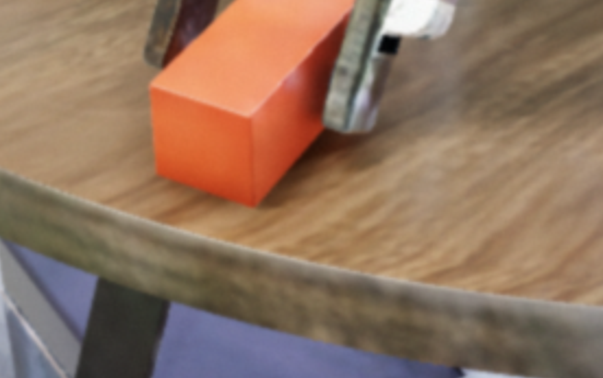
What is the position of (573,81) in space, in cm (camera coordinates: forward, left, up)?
(45.3, -7.2, 2.8)

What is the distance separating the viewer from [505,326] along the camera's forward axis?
395 millimetres

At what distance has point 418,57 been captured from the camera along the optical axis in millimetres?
462

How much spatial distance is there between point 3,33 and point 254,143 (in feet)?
0.36

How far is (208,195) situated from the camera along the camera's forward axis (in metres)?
0.42

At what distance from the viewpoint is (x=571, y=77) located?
1.491 ft

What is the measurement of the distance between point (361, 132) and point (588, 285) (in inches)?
2.78

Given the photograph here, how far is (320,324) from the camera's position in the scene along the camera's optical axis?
1.347ft

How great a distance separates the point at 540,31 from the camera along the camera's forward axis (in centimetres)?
47.1

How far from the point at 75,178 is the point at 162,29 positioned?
0.147ft

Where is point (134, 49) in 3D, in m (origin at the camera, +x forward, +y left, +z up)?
(0.467, 0.047, 0.039)

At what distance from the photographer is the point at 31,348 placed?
108.1 cm

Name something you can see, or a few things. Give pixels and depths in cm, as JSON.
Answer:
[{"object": "red block", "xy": [272, 57], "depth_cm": 41.3}]

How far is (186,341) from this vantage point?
978 millimetres
